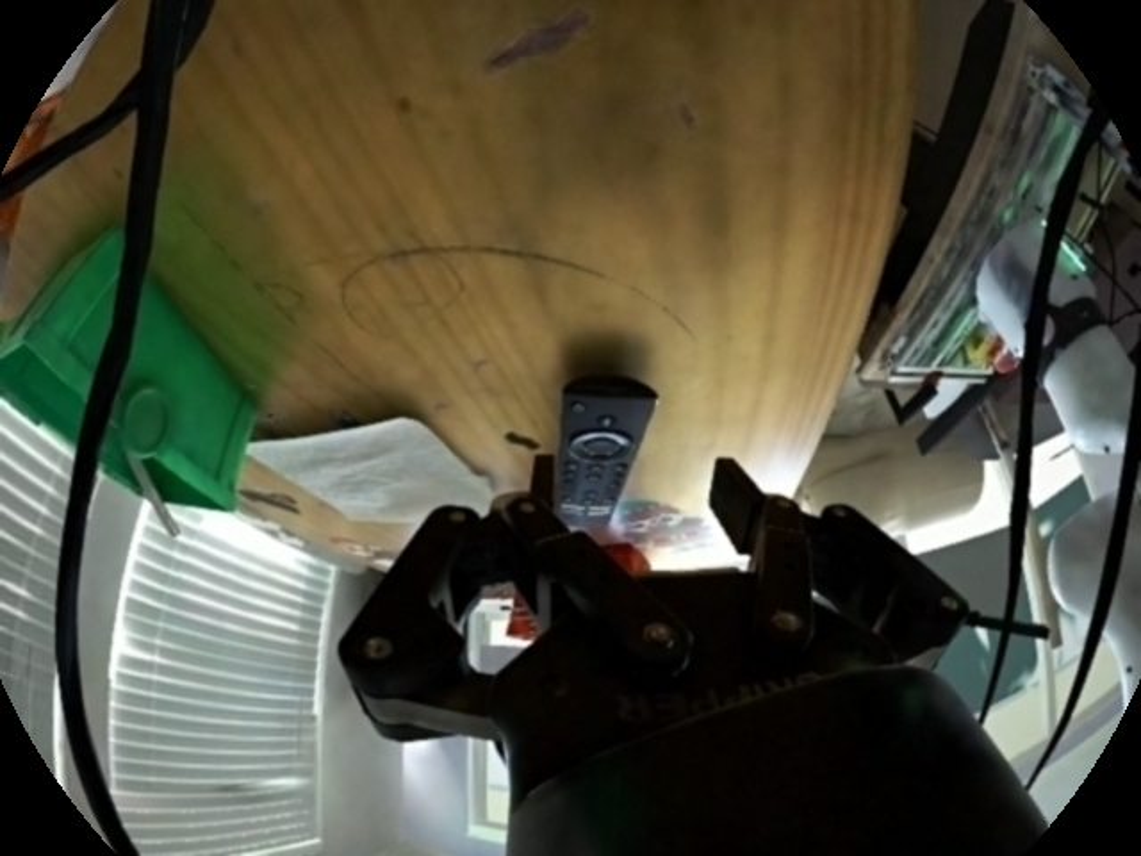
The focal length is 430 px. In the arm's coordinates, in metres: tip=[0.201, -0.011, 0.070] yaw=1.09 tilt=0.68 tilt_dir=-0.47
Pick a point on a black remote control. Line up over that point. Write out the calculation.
Black remote control: pixel (587, 452)
Spot straight below the gripper: (629, 426)
Offset right in the image ≈ -0.016 m
Offset up in the image ≈ -0.022 m
Image right, in the arm's axes = (cos(yaw), sin(yaw)) = (cos(1.09), sin(1.09)) = (0.462, 0.887)
Image up, in the arm's axes = (-sin(yaw), cos(yaw)) = (-0.887, 0.462)
Move = offset right × image right + offset up × image up = -0.016 × (0.462, 0.887) + (-0.022) × (-0.887, 0.462) = (0.012, -0.024) m
New position = tip + move = (0.201, -0.011) + (0.012, -0.024) = (0.213, -0.035) m
Length of the move = √(0.012² + (-0.024)²) = 0.027 m
Lined up before the move (within 0.02 m)? 0.027 ≥ 0.02, so no
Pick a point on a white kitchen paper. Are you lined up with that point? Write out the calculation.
White kitchen paper: pixel (348, 471)
Spot straight below the gripper: (629, 426)
Offset right in the image ≈ -0.167 m
Offset up in the image ≈ -0.086 m
Image right, in the arm's axes = (cos(yaw), sin(yaw)) = (cos(1.09), sin(1.09)) = (0.462, 0.887)
Image up, in the arm's axes = (-sin(yaw), cos(yaw)) = (-0.887, 0.462)
Move = offset right × image right + offset up × image up = -0.167 × (0.462, 0.887) + (-0.086) × (-0.887, 0.462) = (-0.001, -0.188) m
New position = tip + move = (0.201, -0.011) + (-0.001, -0.188) = (0.200, -0.199) m
Length of the move = √((-0.001)² + (-0.188)²) = 0.188 m
Lined up (within 0.02 m)? 0.188 ≥ 0.02, so no
